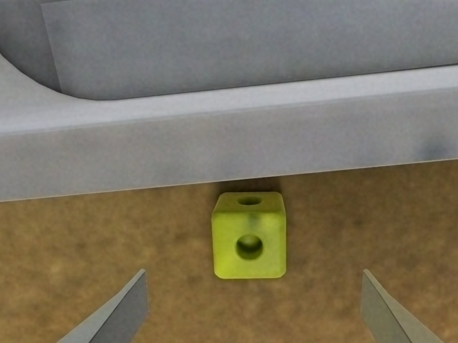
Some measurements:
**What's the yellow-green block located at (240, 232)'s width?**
3 centimetres.

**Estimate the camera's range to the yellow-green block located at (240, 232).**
14 centimetres.

